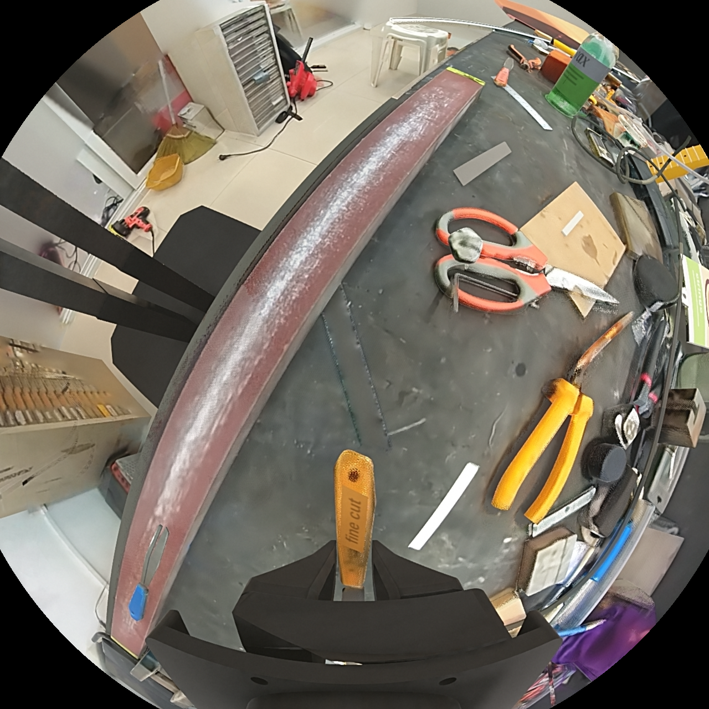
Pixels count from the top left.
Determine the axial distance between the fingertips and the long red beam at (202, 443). approx. 1.3 inches
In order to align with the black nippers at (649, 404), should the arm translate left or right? right
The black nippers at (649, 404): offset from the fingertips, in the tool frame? right 11.5 inches, up 2.3 inches, forward 1.2 inches
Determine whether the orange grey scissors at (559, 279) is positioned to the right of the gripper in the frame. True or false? true
